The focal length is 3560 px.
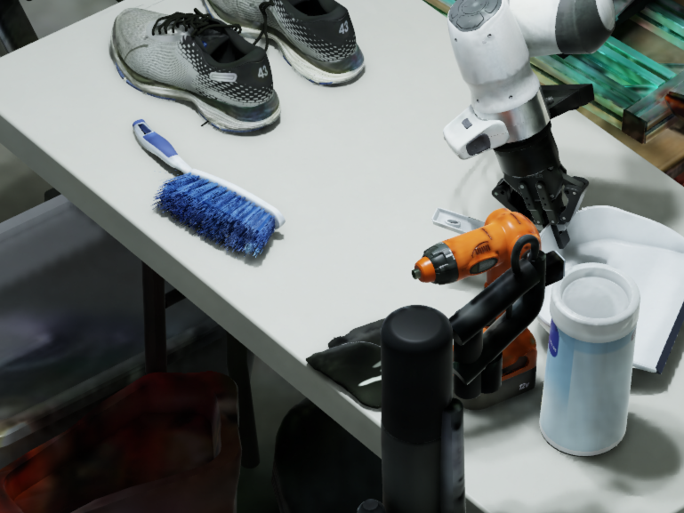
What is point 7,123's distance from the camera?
187.17 inches

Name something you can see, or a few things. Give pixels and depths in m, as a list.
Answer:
- grey shoe (169, 69): 4.756 m

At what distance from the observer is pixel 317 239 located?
14.997 ft

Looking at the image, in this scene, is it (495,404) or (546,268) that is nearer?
(546,268)

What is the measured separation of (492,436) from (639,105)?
818mm

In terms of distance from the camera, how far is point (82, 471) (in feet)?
16.799

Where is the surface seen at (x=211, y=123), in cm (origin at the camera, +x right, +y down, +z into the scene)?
(-17.4, -17.8, 475.0)

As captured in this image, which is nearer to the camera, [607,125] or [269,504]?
[607,125]

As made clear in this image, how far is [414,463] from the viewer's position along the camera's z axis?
4.077 m

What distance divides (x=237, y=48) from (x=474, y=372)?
0.832 metres

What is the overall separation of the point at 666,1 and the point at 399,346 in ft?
4.330

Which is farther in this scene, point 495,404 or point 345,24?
point 345,24

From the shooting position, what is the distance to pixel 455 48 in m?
4.321

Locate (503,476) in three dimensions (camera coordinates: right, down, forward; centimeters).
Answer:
(19.3, 26.3, 424.5)

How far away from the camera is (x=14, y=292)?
5411 millimetres

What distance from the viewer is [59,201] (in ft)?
18.253

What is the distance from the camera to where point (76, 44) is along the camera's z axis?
192.04 inches

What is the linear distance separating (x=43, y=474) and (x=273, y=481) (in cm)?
41.9
